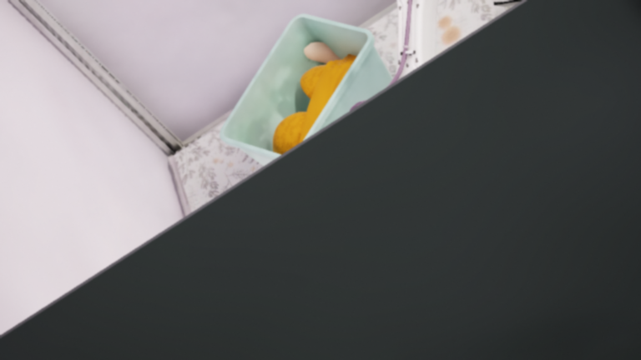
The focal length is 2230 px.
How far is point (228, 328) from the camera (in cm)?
293.2
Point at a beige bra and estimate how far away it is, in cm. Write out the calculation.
Pixel: (316, 50)
Edge pixels: (304, 48), (337, 56)
Size in pixels = sqrt((337 - 304)^2 + (56 - 48)^2) = 34 px
Physical size: about 6.5 cm
Distance from the camera = focal length * physical size / size in pixels = 2230 * 6.5 / 34 = 426.3 cm
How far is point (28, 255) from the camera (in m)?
3.38
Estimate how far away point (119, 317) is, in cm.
286.8
